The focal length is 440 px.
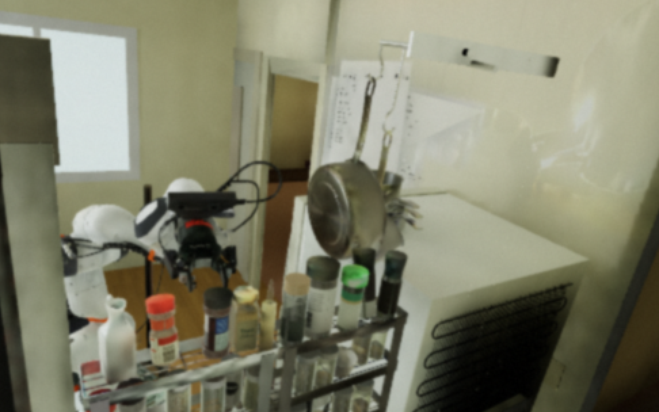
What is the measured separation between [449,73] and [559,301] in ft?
3.532

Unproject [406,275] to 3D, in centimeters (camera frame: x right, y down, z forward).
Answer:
(20.4, 18.6, 116.5)

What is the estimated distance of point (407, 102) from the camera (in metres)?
2.218

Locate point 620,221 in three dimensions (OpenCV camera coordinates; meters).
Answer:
(0.939, 0.050, 1.423)

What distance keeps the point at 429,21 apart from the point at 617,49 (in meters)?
0.880

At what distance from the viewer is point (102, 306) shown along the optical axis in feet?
4.355

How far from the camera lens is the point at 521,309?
132.5 cm

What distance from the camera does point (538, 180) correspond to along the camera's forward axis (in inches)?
64.98

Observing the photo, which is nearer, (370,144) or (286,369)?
(286,369)

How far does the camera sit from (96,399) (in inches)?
24.64

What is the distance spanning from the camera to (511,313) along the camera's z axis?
4.250 ft

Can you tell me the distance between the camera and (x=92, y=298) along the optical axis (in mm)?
1300

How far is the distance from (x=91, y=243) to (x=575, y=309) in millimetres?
1589

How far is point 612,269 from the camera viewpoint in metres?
1.454

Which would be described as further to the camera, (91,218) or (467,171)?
(467,171)

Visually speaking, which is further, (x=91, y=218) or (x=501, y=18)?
(x=501, y=18)

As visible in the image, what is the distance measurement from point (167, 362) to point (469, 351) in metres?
0.877
